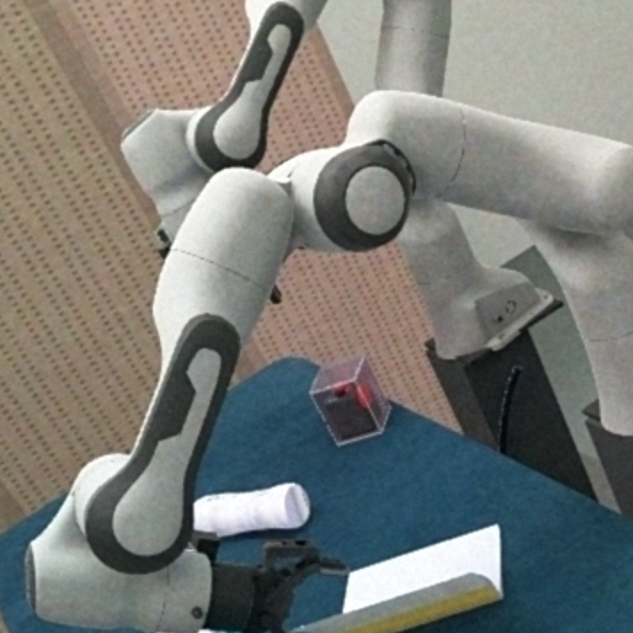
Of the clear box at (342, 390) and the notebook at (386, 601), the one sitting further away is the clear box.
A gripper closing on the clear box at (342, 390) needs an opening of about 11 cm.
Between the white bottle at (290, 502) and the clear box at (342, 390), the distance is 22 cm.
